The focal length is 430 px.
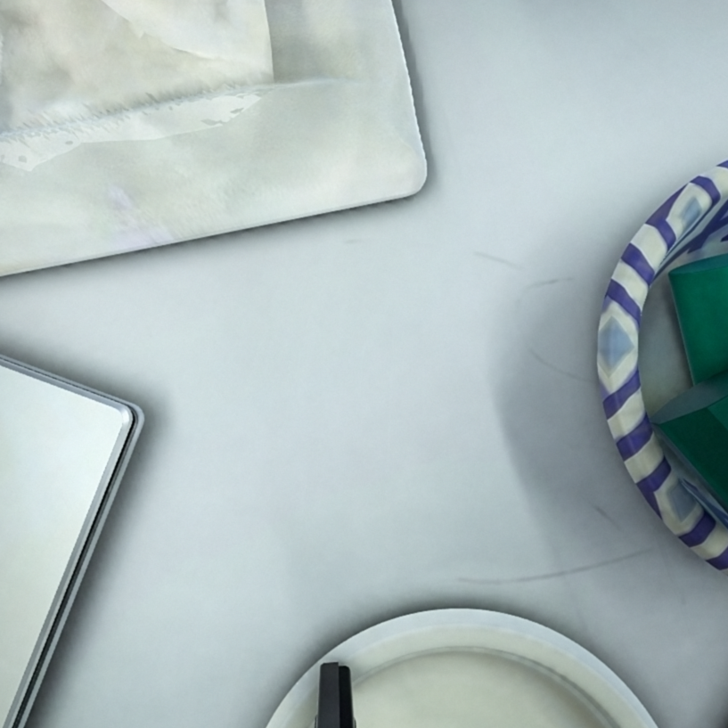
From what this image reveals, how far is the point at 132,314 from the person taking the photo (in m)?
0.166

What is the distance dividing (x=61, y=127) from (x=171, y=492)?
13.6 cm

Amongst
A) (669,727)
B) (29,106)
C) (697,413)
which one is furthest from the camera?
(669,727)

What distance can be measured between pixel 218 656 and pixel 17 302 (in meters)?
0.159

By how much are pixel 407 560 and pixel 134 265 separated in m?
0.159

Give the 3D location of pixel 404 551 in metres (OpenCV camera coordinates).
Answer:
(0.015, 0.072, 0.169)

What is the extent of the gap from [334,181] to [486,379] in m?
0.096

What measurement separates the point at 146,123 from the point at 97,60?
3.1cm

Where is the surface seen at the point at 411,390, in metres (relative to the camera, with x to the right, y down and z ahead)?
(0.018, 0.010, 0.172)

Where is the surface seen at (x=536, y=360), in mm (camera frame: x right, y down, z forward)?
(68, -2, 175)

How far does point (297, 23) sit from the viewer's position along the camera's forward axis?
158mm

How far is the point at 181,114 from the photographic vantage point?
139mm

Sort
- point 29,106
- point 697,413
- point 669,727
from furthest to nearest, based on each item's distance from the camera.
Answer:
point 669,727
point 29,106
point 697,413

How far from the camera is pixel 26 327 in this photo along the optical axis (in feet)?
0.536

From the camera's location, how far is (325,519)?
167mm

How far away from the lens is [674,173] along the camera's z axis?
0.182 meters

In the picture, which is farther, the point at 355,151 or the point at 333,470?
the point at 333,470

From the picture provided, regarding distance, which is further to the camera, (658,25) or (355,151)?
(658,25)

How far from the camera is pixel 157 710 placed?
0.161 metres

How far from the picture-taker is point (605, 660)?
0.172 metres

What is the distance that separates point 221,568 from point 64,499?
0.061m

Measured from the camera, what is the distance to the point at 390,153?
151 mm
